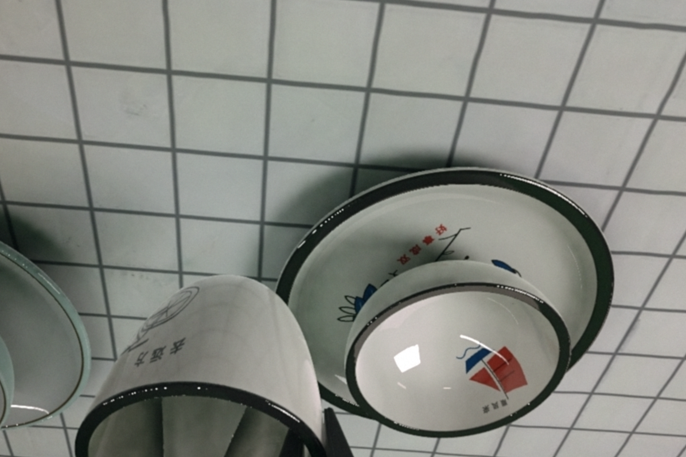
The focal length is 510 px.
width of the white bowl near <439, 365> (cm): 11.1
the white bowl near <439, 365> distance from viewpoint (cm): 31.1
